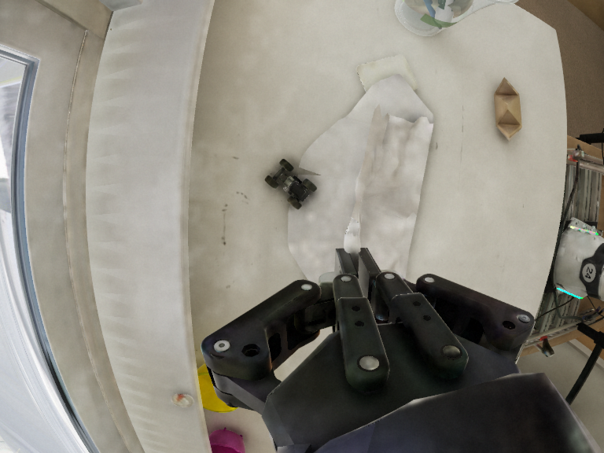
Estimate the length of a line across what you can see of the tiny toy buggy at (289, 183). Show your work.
Physical size ≈ 3.2 cm
Endpoints: (276, 172), (306, 198)
Apparent size = √((306 − 276)² + (198 − 172)²) = 40 px
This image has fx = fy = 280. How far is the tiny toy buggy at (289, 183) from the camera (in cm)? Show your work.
Distance from the camera = focal length × physical size ÷ apparent size = 280 × 3.2 ÷ 40 = 22.4 cm
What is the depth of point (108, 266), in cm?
17.0
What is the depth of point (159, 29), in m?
0.141
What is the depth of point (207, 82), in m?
0.217
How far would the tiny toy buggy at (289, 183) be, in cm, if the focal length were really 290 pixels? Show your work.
Distance from the camera = focal length × physical size ÷ apparent size = 290 × 3.2 ÷ 40 = 23.2 cm
